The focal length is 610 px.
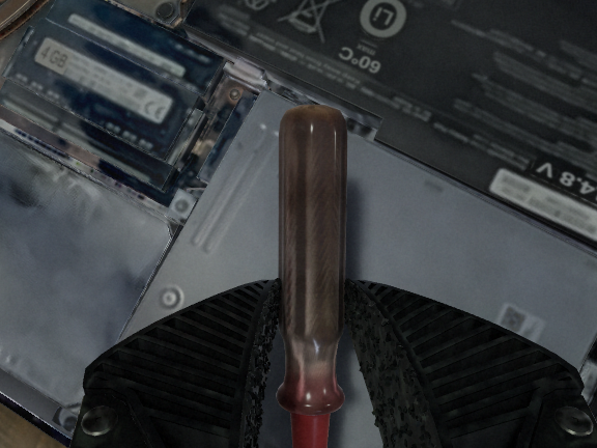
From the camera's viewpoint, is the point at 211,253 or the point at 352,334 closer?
the point at 352,334

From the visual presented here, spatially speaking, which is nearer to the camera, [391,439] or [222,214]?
[391,439]

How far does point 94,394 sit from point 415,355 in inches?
2.01

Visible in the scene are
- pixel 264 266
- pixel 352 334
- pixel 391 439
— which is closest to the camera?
pixel 391 439

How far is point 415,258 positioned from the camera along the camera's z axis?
19.1 centimetres

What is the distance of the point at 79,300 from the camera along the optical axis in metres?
0.201

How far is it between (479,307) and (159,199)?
11.1 cm

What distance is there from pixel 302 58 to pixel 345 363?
99 millimetres

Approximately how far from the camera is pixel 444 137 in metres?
0.194

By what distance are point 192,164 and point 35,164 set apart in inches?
2.15

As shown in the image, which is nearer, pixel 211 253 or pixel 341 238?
pixel 341 238

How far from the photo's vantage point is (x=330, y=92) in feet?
0.651

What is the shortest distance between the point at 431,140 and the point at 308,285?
3.38 inches

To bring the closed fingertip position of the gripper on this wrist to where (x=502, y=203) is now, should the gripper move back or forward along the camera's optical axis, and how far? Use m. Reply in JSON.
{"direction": "forward", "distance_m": 0.054}

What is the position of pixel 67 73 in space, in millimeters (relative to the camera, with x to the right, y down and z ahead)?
(-80, -52, 207)

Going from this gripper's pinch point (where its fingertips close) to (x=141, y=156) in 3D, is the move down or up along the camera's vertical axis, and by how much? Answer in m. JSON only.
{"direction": "up", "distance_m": 0.034}

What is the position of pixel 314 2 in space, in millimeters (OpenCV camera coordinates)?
(5, -74, 203)

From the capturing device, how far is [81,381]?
19.8cm

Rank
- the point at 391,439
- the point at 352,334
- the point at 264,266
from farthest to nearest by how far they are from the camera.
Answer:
1. the point at 264,266
2. the point at 352,334
3. the point at 391,439

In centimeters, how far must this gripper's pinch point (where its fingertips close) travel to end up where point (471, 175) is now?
7.8

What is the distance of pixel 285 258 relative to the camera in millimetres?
131

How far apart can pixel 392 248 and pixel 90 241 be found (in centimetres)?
10.0

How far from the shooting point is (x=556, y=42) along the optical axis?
195 mm

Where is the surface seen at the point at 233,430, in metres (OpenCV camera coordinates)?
(-0.009, 0.029, 0.085)

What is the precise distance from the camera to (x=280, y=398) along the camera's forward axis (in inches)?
5.36

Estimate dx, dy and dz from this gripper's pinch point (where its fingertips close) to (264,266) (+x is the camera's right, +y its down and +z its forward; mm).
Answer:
(-14, 2, 55)

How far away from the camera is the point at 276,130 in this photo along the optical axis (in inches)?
7.84
